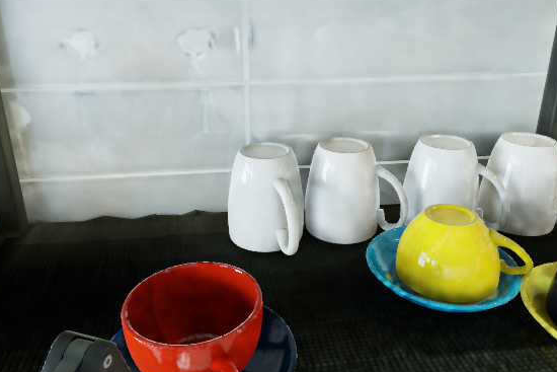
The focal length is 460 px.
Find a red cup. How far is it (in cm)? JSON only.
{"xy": [186, 358], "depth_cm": 26.6}
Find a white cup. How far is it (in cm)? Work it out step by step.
Position in the image: (350, 210)
Endpoints: (356, 138), (356, 243)
Span in pixels = 243 - 138 = 105 px
True span ≈ 11.6 cm
Distance = focal length × true span / span in pixels = 460 × 11.6 / 105 = 50.8 cm
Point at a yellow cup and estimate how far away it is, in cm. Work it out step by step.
Position in the image: (464, 248)
Endpoints: (431, 297), (485, 226)
Span in pixels = √((485 - 431)² + (297 - 226)²) = 89 px
True span ≈ 7.9 cm
Distance = focal length × true span / span in pixels = 460 × 7.9 / 89 = 40.8 cm
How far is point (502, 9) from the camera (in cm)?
52.9
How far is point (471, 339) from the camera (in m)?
0.373
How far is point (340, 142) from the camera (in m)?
0.523
